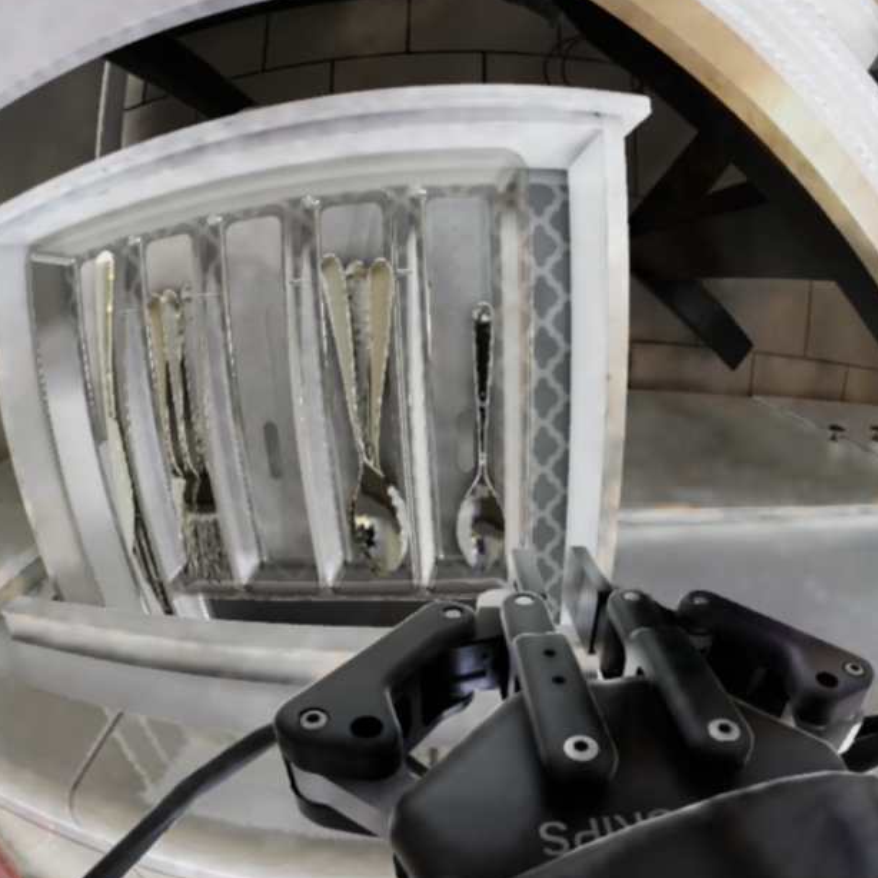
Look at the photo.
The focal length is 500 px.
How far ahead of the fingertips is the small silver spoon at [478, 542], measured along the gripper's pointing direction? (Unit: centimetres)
I'd say 15.7 centimetres.
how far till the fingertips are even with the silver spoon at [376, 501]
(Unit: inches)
5.8 inches from the fingertips.
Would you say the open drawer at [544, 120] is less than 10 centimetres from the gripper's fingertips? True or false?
False.
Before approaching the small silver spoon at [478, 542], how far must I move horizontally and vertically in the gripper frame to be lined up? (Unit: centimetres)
It's 1.7 centimetres to the left and 5.4 centimetres down.
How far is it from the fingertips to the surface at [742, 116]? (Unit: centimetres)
30.9 centimetres, roughly.
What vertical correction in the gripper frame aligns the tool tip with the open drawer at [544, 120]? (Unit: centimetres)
In the gripper frame, the vertical correction needed to align with the open drawer at [544, 120] is 18.5 centimetres up.
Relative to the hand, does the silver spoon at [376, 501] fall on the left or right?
Looks like left.
